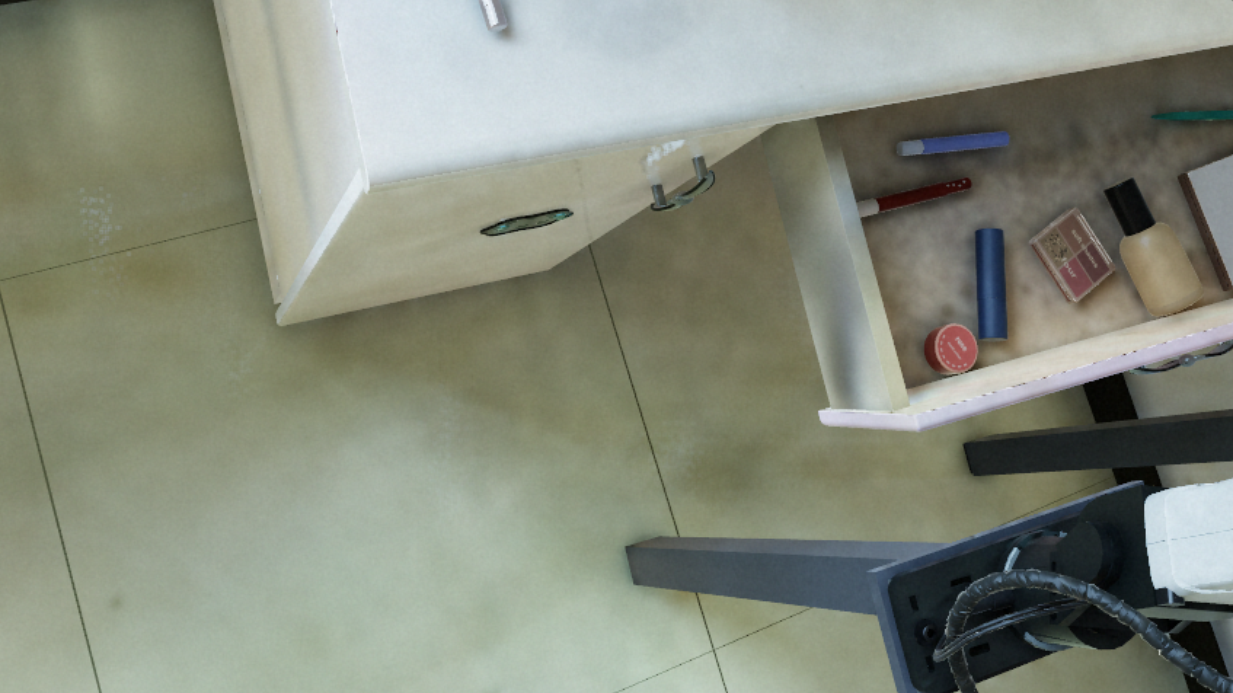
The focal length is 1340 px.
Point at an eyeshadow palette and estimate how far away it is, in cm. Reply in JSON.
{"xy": [1079, 267], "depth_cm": 106.1}
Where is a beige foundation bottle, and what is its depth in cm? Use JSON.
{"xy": [1162, 258], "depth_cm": 105.7}
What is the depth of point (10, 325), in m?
1.320
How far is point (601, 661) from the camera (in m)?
1.458
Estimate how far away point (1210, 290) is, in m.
1.120
